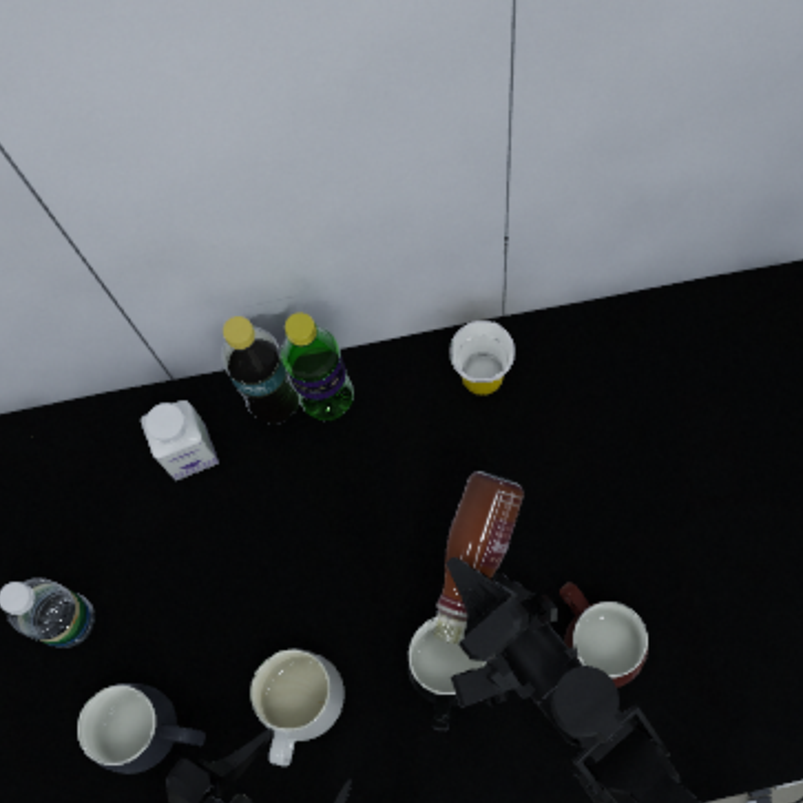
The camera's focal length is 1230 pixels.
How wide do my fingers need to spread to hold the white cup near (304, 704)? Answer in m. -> 0.09 m.
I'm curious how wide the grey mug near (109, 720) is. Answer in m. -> 0.10 m.
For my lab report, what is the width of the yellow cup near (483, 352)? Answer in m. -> 0.08 m.
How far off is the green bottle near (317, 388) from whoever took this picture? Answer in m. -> 1.35 m.
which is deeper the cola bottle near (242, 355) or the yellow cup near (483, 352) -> The yellow cup.
